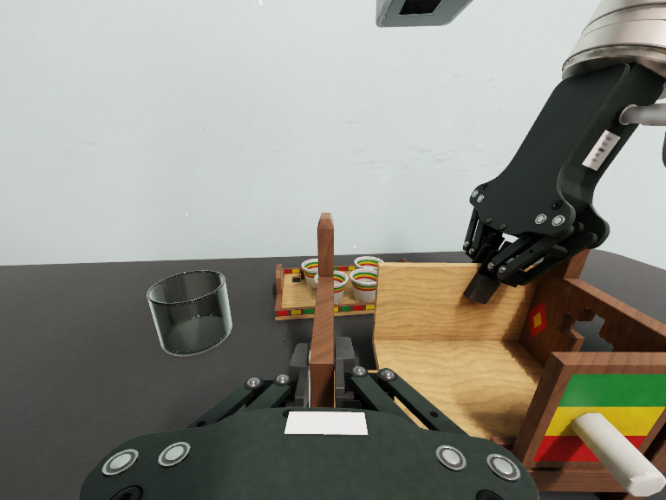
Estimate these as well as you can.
(1) How much is the distance from the end board near (325, 296) to the dark glass near (199, 321)? Answer in cm. A rough figure will do. Answer in a sentence.
Solution: It comes to 14 cm.
(2) Less than 10 cm between the lens and the end board near (325, 296)? Reply YES or NO.
Solution: NO
(3) depth of the dark glass near (199, 321)
Answer in cm. A rough figure will do. Answer in a sentence.
Solution: It's 22 cm away.
